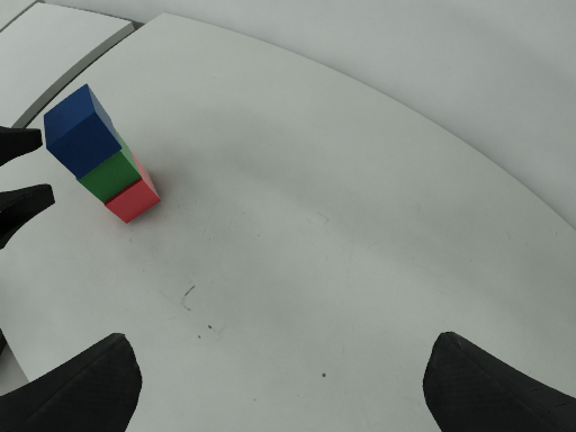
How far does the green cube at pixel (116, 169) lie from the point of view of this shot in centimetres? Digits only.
24.5
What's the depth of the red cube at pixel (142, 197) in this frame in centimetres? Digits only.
29.4
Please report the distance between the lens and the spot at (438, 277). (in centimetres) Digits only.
27.8
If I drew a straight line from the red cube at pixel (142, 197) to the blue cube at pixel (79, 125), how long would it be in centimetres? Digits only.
12.2
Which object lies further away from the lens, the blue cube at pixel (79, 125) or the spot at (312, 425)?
spot at (312, 425)
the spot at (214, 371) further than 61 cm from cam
No
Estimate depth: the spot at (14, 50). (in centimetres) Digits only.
56.0
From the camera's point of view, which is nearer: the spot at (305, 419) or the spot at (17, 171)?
spot at (305, 419)
